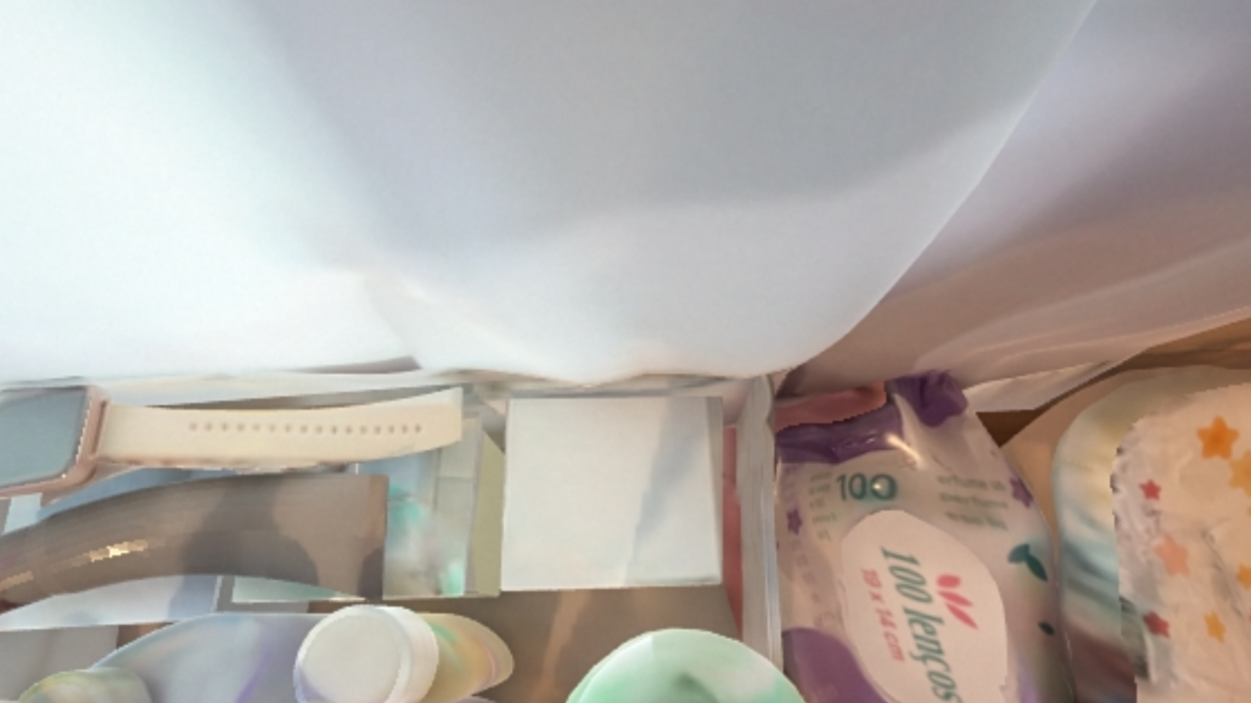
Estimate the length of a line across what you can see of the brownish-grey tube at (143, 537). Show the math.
True span ≈ 13.5 cm
Endpoints: (9, 539), (386, 536)
Span in the image = √((386 - 9)² + (539 - 536)²) = 377 px
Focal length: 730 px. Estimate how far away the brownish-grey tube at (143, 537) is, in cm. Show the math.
Distance = focal length × true span / span in the image = 730 × 13.5 / 377 = 26.1 cm
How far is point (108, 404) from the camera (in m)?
0.272
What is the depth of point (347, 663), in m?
0.223
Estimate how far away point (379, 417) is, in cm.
28.3
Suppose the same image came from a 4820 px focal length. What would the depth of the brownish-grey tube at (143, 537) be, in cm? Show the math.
Distance = focal length × true span / span in the image = 4820 × 13.5 / 377 = 172.6 cm
